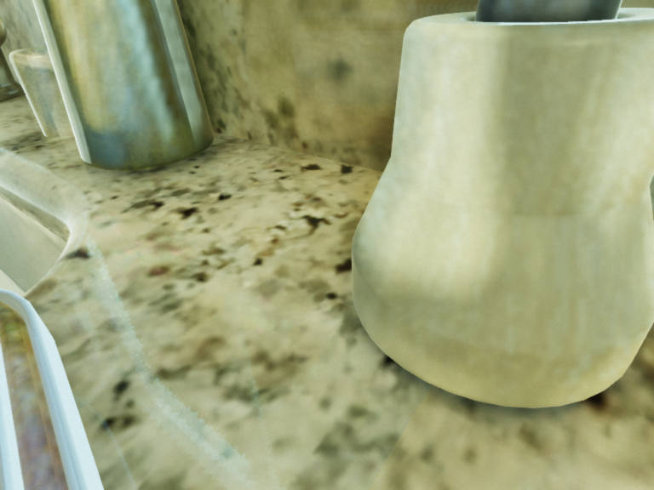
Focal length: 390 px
real distance the cream-white rounded container at (502,284) to the point at (134,258) - 0.12 m
lens-to-point at (134,258) distance - 0.14 m
foreground pick, the point at (653,190) vs the cream-white rounded container at (502,284) - the cream-white rounded container at (502,284)
straight-line distance the point at (255,443) to the point at (479,225) - 0.06 m
the point at (563,430) to the point at (302,481) dist - 0.05 m
